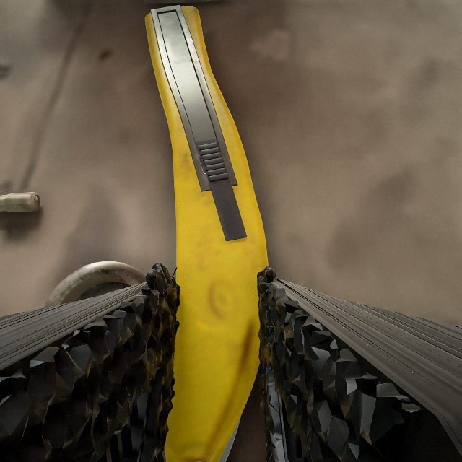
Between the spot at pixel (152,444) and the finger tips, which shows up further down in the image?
In the image, the spot at pixel (152,444) appears further down.

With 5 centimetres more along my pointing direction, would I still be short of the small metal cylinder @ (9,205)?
nope

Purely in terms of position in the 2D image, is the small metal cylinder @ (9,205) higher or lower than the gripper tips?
The small metal cylinder @ (9,205) is higher in the 2D image.

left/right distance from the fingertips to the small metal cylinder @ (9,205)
For the fingers to line up with the small metal cylinder @ (9,205), the hand should shift 5.3 centimetres left.

